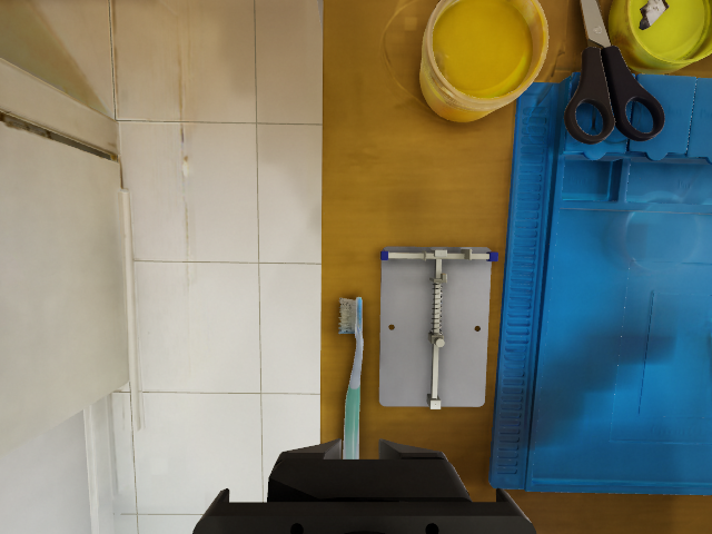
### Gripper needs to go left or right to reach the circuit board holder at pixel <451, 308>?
right

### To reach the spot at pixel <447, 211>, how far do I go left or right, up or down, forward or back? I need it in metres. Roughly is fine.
right by 0.06, up by 0.16, forward by 0.01

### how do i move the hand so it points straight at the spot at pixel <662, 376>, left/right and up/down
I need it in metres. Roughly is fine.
right by 0.23, up by 0.04

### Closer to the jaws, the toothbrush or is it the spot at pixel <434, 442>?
toothbrush

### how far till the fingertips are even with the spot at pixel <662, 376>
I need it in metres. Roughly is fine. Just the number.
0.03

